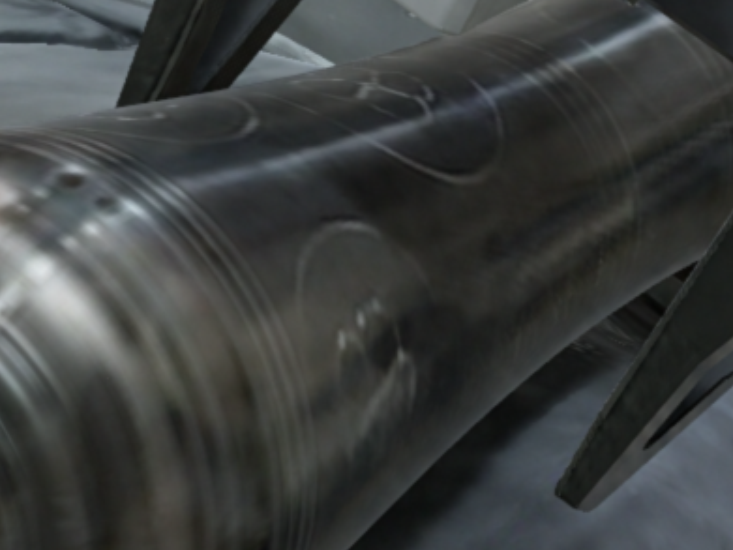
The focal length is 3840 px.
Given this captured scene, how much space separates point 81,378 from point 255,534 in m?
0.036

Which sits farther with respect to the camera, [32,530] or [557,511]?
[557,511]

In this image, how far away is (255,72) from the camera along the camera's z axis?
0.771m

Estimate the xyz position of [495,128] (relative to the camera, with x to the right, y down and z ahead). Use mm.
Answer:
(22, -25, 648)

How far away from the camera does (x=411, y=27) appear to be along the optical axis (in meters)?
0.848

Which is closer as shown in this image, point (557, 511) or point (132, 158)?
point (132, 158)

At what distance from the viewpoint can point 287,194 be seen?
0.587 m

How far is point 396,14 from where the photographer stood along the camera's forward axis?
0.851 metres

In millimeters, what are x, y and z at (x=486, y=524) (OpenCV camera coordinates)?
(21, 43, 667)

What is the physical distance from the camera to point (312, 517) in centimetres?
57.1

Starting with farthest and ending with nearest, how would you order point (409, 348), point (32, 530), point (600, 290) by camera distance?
point (600, 290) > point (409, 348) > point (32, 530)

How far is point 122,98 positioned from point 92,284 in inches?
4.44

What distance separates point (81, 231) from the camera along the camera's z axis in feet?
1.801

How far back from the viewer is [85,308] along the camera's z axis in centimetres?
54.2

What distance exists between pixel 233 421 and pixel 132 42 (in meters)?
0.262

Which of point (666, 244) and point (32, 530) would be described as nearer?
point (32, 530)

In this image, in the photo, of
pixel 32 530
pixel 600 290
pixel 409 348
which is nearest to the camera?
pixel 32 530

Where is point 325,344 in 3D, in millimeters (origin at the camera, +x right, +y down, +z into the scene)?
(-6, 10, 574)

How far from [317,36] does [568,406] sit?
0.537ft

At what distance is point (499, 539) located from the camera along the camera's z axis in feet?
2.185

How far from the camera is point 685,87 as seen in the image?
2.302 ft

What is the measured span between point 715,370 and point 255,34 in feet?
0.333

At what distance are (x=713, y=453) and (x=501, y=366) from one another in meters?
0.086
